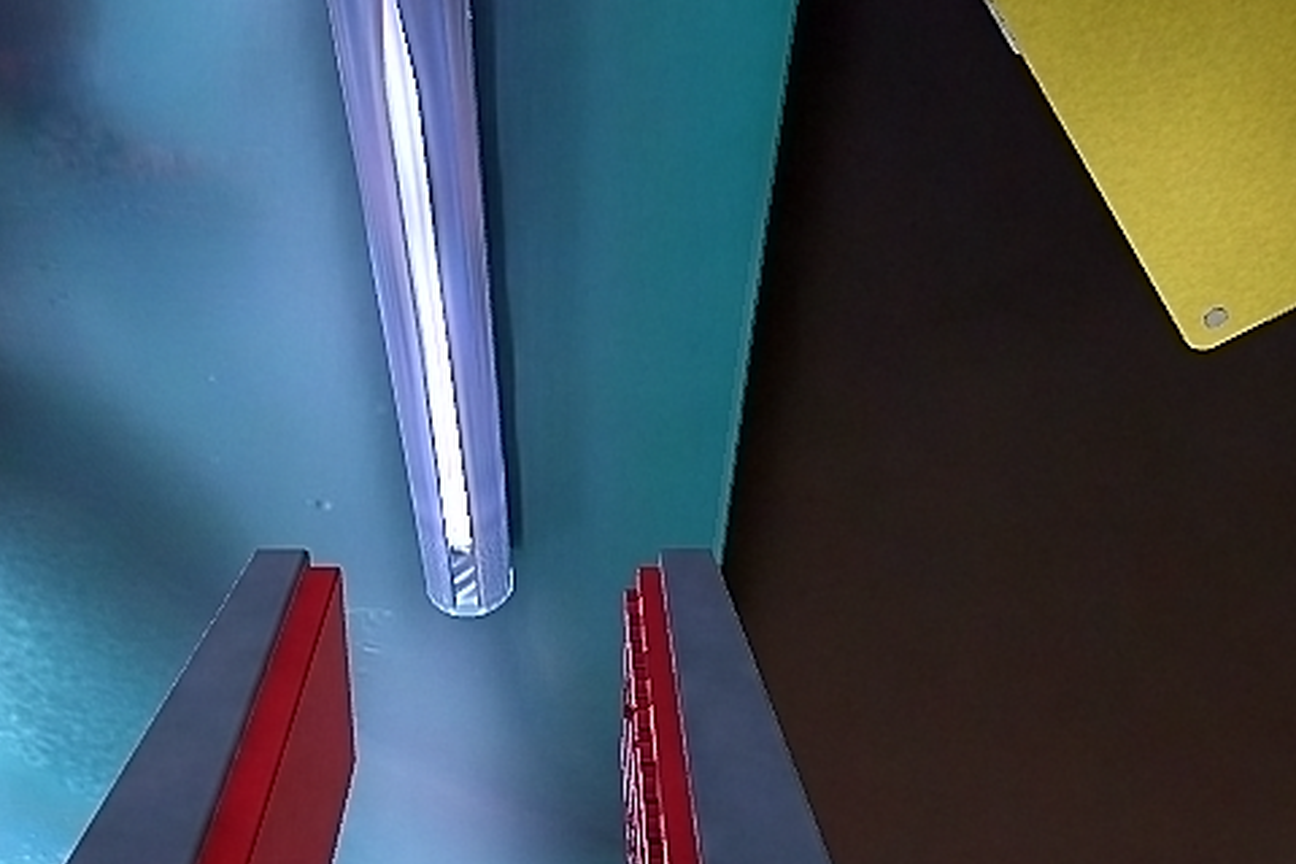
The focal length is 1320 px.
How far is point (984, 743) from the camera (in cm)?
141.6
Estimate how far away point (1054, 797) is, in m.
1.475
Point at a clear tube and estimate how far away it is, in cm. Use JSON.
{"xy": [441, 344], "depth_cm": 17.0}
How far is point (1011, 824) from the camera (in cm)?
150.7
